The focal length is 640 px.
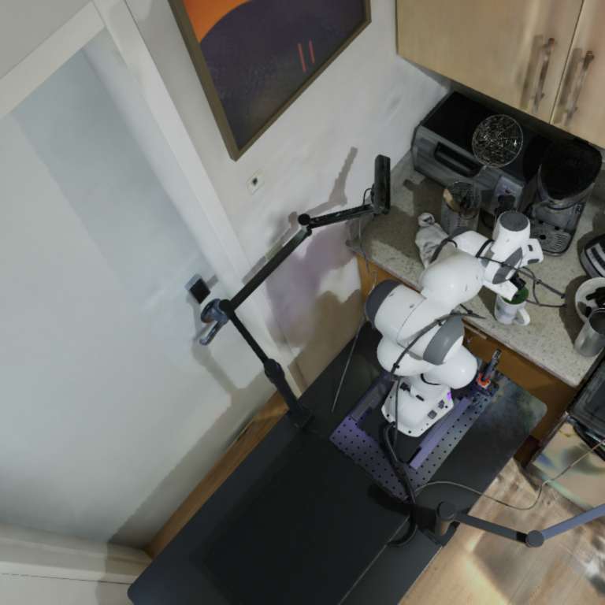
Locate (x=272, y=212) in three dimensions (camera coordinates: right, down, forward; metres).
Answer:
(-0.078, -0.239, 1.689)

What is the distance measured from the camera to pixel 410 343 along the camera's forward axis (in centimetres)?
128.9

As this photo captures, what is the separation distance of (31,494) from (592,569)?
200.2 centimetres

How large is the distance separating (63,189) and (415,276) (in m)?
1.169

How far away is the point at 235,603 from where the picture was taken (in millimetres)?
1792

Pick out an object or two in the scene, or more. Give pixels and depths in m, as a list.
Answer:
- white bowl (584, 287): 1.913 m
- kitchen utensil (461, 206): 2.008 m

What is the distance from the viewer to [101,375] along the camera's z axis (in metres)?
1.753

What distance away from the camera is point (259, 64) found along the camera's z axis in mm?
1300

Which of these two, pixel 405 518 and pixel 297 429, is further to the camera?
pixel 297 429

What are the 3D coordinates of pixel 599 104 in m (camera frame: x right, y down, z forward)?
(0.656, -0.437, 1.406)

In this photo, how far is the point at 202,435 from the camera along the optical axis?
98.86 inches

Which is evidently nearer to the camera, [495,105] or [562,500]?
[495,105]

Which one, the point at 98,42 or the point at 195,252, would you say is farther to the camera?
the point at 195,252

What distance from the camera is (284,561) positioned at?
1737 mm

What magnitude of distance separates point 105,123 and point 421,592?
6.781 feet

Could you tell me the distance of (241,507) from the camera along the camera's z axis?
1.902 meters

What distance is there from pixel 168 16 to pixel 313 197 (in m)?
0.814

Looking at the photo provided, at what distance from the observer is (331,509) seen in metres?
1.778
